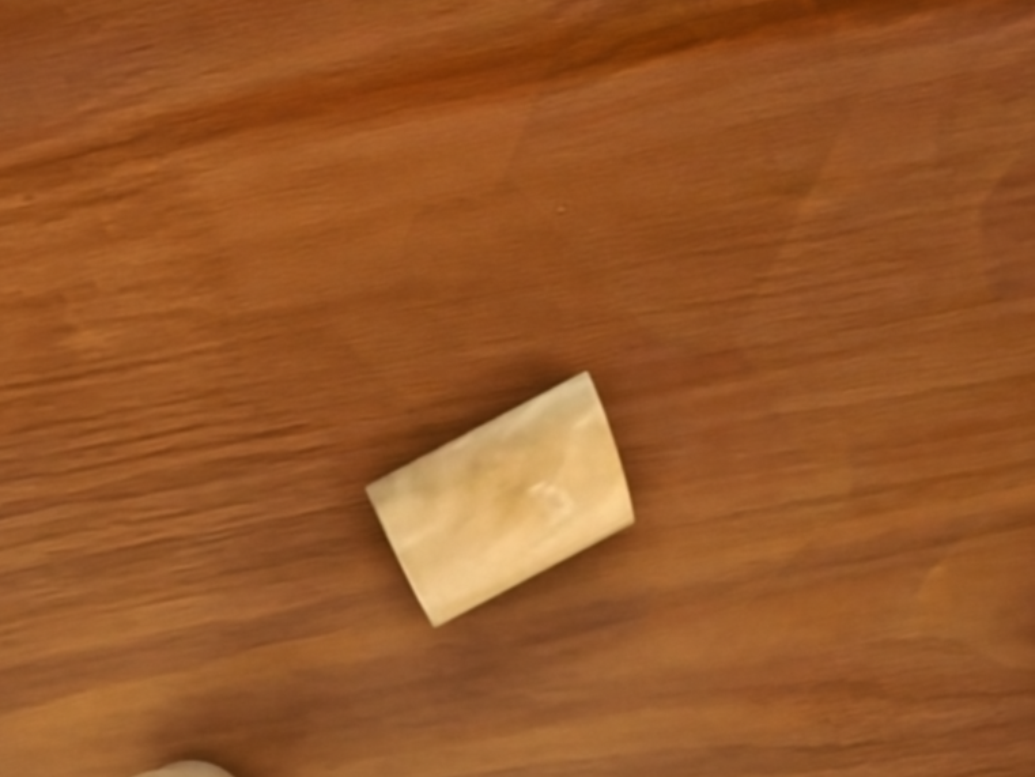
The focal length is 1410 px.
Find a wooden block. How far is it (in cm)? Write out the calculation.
Position in the image: (531, 521)
Edge pixels: (397, 558), (614, 444)
Span in pixels = √((614 - 397)² + (558 - 444)²) = 245 px
Actual span ≈ 4.9 cm
Depth = focal length · actual span / span in pixels = 1410 · 4.9 / 245 = 28.2 cm
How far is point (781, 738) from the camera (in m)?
0.308
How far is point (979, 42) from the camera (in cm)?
31.7
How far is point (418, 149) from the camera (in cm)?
31.7
